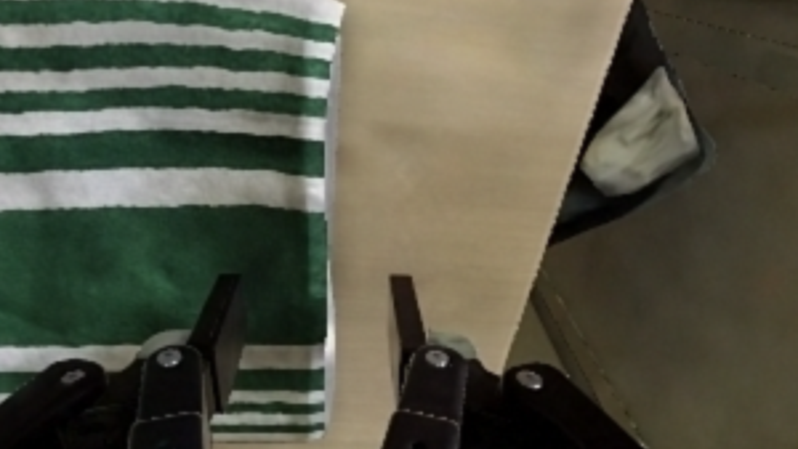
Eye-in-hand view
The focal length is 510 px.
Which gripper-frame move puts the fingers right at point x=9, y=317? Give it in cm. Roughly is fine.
Left 11 centimetres; down 2 centimetres; forward 1 centimetre
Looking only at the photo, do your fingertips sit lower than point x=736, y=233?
Yes
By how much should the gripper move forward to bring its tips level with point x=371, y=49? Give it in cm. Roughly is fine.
1 centimetre
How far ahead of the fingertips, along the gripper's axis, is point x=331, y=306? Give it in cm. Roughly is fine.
2 centimetres
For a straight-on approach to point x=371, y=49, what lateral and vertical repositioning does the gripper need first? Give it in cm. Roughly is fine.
Right 2 centimetres; up 7 centimetres
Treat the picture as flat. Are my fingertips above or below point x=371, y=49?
Below
